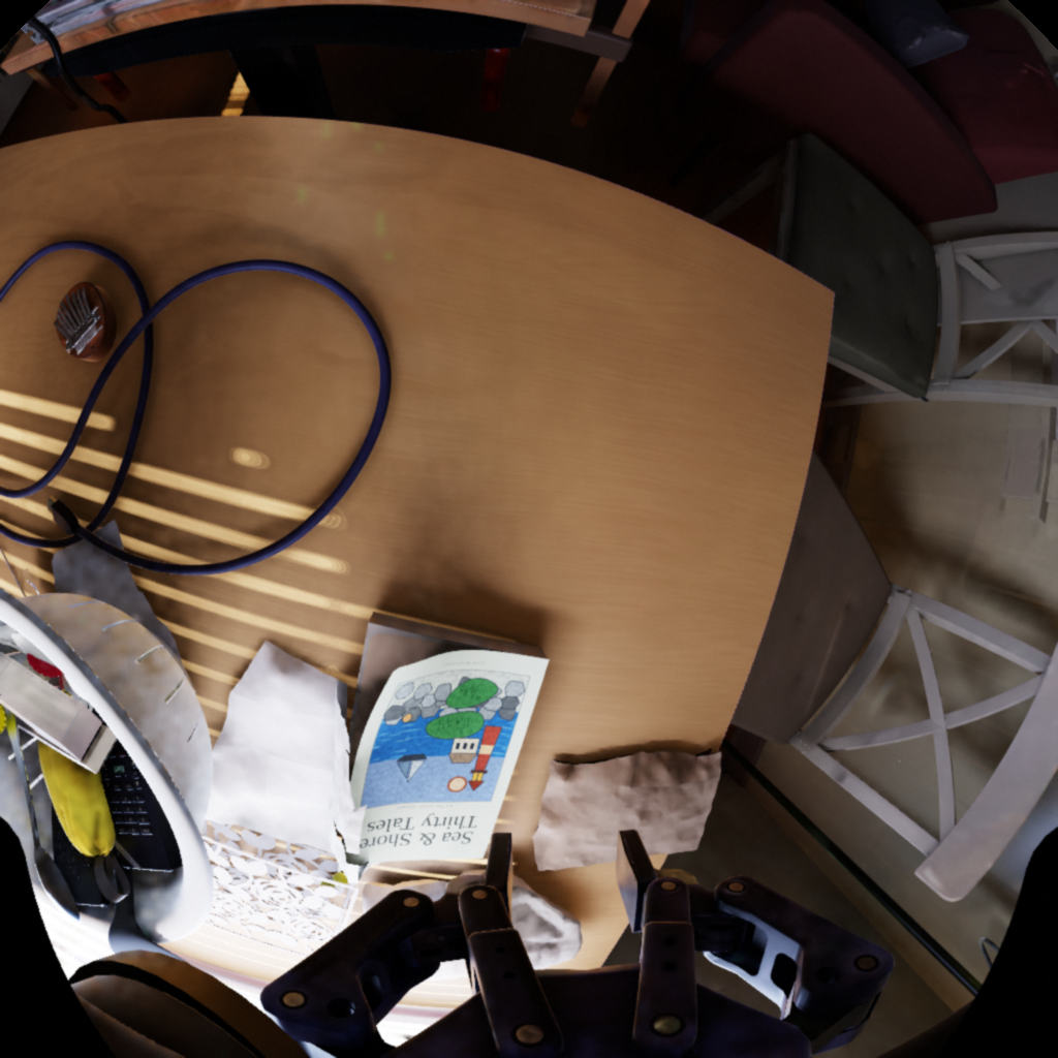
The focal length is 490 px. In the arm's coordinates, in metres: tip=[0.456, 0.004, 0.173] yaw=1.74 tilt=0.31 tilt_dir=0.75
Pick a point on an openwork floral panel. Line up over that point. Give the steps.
Openwork floral panel: pixel (314, 903)
Going straight down, the gripper lands at: (504, 665)
Offset right in the image ≈ -0.177 m
Offset up in the image ≈ -0.237 m
Image right, in the arm's axes = (cos(yaw), sin(yaw)) = (cos(1.74), sin(1.74)) = (-0.168, 0.986)
Image up, in the arm's axes = (-sin(yaw), cos(yaw)) = (-0.986, -0.168)
Move = offset right × image right + offset up × image up = -0.177 × (-0.168, 0.986) + (-0.237) × (-0.986, -0.168) = (0.263, -0.135) m
Goal = tip + move = (0.456, 0.004) + (0.263, -0.135) = (0.719, -0.131) m
Distance to move = √(0.263² + (-0.135)²) = 0.296 m
Lined up to begin with (within 0.02 m)? 0.296 ≥ 0.02, so no
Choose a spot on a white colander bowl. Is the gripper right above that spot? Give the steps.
White colander bowl: pixel (157, 744)
Going straight down, the gripper lands at: (504, 665)
Offset right in the image ≈ -0.202 m
Offset up in the image ≈ -0.003 m
Image right, in the arm's axes = (cos(yaw), sin(yaw)) = (cos(1.74), sin(1.74)) = (-0.168, 0.986)
Image up, in the arm's axes = (-sin(yaw), cos(yaw)) = (-0.986, -0.168)
Move = offset right × image right + offset up × image up = -0.202 × (-0.168, 0.986) + (-0.003) × (-0.986, -0.168) = (0.037, -0.199) m
Goal = tip + move = (0.456, 0.004) + (0.037, -0.199) = (0.493, -0.195) m
Distance to move = √(0.037² + (-0.199)²) = 0.202 m
Lined up (within 0.02 m)? 0.202 ≥ 0.02, so no
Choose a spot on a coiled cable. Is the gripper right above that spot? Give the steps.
Coiled cable: pixel (371, 325)
Going straight down, the gripper lands at: (504, 665)
Offset right in the image ≈ -0.084 m
Offset up in the image ≈ 0.226 m
Image right, in the arm's axes = (cos(yaw), sin(yaw)) = (cos(1.74), sin(1.74)) = (-0.168, 0.986)
Image up, in the arm's axes = (-sin(yaw), cos(yaw)) = (-0.986, -0.168)
Move = offset right × image right + offset up × image up = -0.084 × (-0.168, 0.986) + 0.226 × (-0.986, -0.168) = (-0.209, -0.121) m
Goal = tip + move = (0.456, 0.004) + (-0.209, -0.121) = (0.247, -0.117) m
Distance to move = √((-0.209)² + (-0.121)²) = 0.241 m
Lined up (within 0.02 m)? 0.241 ≥ 0.02, so no
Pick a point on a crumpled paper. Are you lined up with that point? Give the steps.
Crumpled paper: pixel (638, 795)
Going straight down, the gripper lands at: (504, 665)
Offset right in the image ≈ 0.112 m
Offset up in the image ≈ -0.137 m
Image right, in the arm's axes = (cos(yaw), sin(yaw)) = (cos(1.74), sin(1.74)) = (-0.168, 0.986)
Image up, in the arm's axes = (-sin(yaw), cos(yaw)) = (-0.986, -0.168)
Move = offset right × image right + offset up × image up = 0.112 × (-0.168, 0.986) + (-0.137) × (-0.986, -0.168) = (0.116, 0.133) m
Goal = tip + move = (0.456, 0.004) + (0.116, 0.133) = (0.572, 0.137) m
Distance to move = √(0.116² + 0.133²) = 0.176 m
Lined up (within 0.02 m)? 0.176 ≥ 0.02, so no
